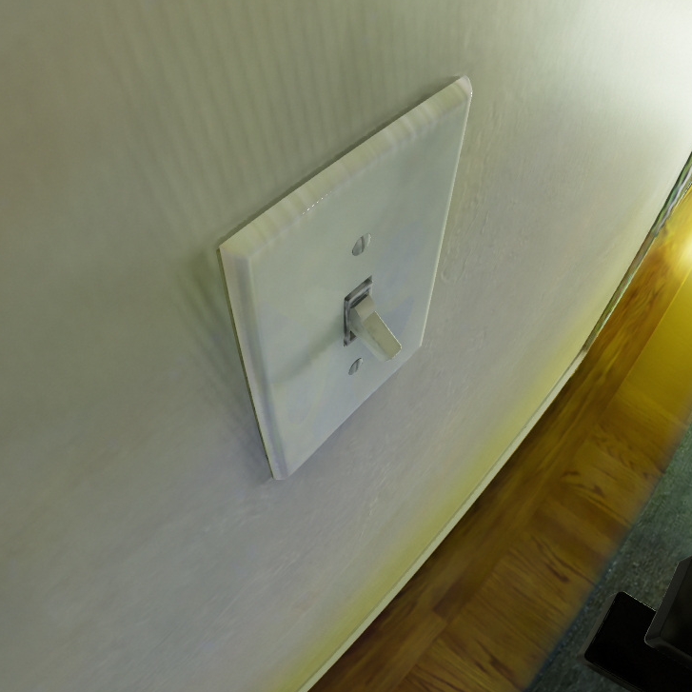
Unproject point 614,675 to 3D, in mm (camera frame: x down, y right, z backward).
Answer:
(86, 66, -134)

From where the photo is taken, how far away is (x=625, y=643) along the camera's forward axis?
13.8 centimetres

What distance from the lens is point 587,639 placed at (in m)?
0.144

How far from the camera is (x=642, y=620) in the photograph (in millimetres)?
141

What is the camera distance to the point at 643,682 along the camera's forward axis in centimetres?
13.2

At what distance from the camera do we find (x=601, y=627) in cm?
14.1

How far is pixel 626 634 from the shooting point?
0.139 meters

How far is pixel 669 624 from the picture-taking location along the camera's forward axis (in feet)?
0.344

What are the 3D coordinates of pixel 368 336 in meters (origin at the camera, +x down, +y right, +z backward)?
(-0.003, 0.007, -0.180)

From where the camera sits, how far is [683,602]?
0.352 feet

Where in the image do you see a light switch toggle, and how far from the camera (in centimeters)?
(362, 318), 17.8 centimeters
